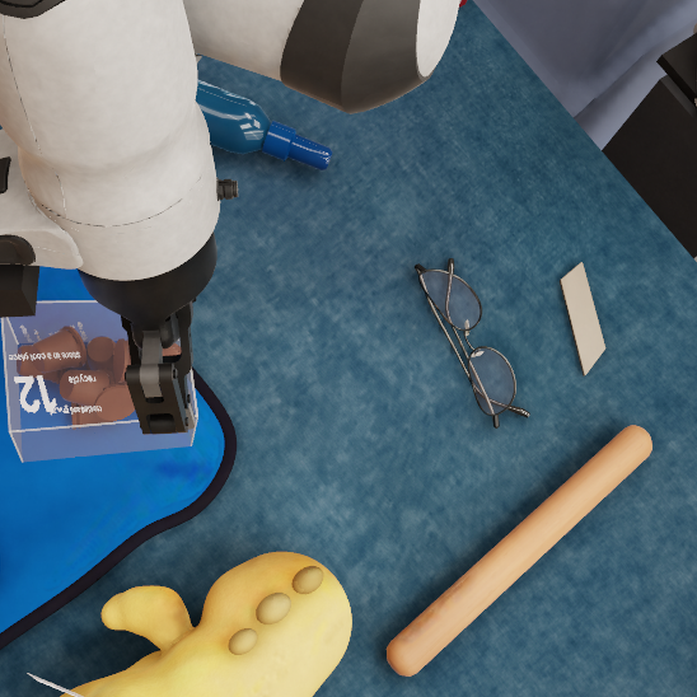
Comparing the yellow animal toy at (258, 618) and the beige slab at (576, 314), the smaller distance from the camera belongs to the yellow animal toy.
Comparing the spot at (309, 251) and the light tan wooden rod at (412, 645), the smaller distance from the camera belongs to the light tan wooden rod at (412, 645).
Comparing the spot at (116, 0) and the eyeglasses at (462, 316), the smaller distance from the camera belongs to the spot at (116, 0).
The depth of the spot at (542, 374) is 32 in.
